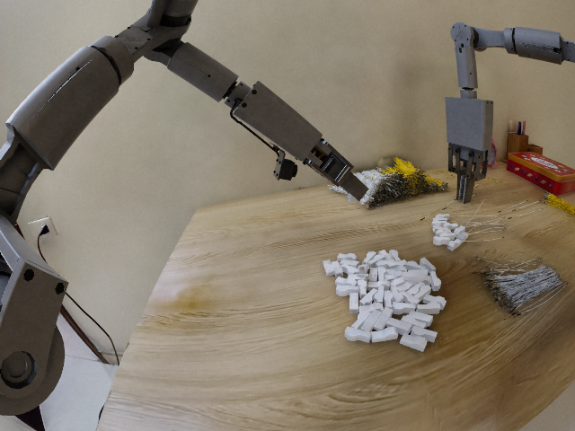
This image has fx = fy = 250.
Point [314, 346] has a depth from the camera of 0.232m.
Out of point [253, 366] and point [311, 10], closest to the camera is point [253, 366].
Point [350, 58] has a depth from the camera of 0.499m.
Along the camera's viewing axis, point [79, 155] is 0.534m out.
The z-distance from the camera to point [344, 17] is 0.452m.
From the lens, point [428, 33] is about 0.464m away.
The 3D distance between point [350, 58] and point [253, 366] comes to 0.616m.
